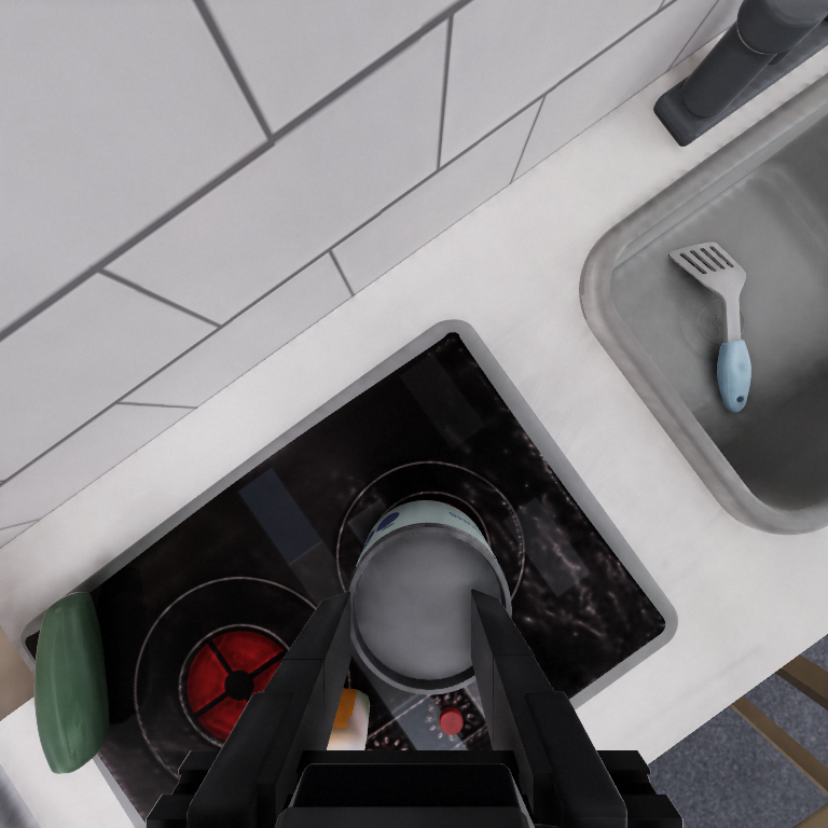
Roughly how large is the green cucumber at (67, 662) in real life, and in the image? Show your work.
Real span ≈ 7.5 cm
Edge pixels: (61, 597), (77, 769)
Span in the image = √((77 - 61)² + (769 - 597)²) = 173 px
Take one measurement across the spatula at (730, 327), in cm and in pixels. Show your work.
Real span ≈ 10.4 cm
Edge pixels: (699, 243), (750, 379)
Span in the image = √((750 - 699)² + (379 - 243)²) = 145 px
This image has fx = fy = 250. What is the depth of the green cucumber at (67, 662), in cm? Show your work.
Depth = focal length · real span / span in the image = 250 · 7.5 / 173 = 10.8 cm
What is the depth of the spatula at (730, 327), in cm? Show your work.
Depth = focal length · real span / span in the image = 250 · 10.4 / 145 = 17.9 cm
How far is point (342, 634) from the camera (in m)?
0.084
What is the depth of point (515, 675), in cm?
6.5
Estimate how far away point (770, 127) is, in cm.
12.5
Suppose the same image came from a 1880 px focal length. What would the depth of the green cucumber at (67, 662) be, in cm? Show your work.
Depth = focal length · real span / span in the image = 1880 · 7.5 / 173 = 81.5 cm
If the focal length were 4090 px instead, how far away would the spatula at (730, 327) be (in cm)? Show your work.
Depth = focal length · real span / span in the image = 4090 · 10.4 / 145 = 293.4 cm
